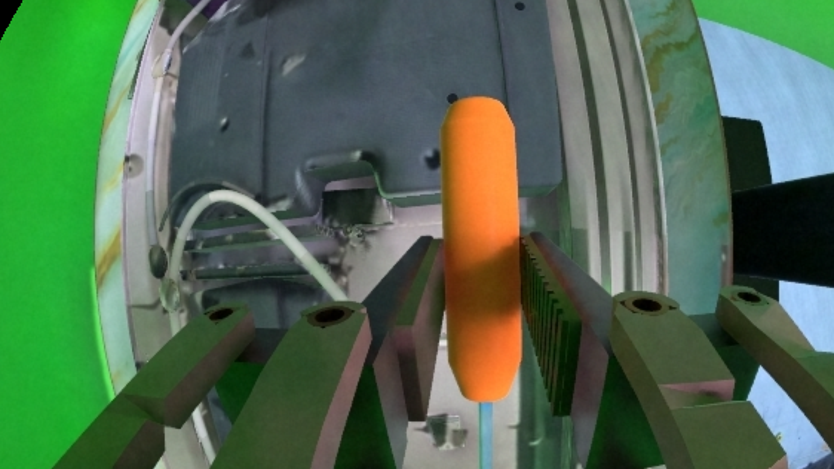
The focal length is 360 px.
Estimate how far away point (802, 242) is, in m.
0.324
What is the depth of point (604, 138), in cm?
18.0
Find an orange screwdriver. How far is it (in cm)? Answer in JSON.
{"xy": [466, 166], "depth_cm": 9.6}
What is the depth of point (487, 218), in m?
0.097
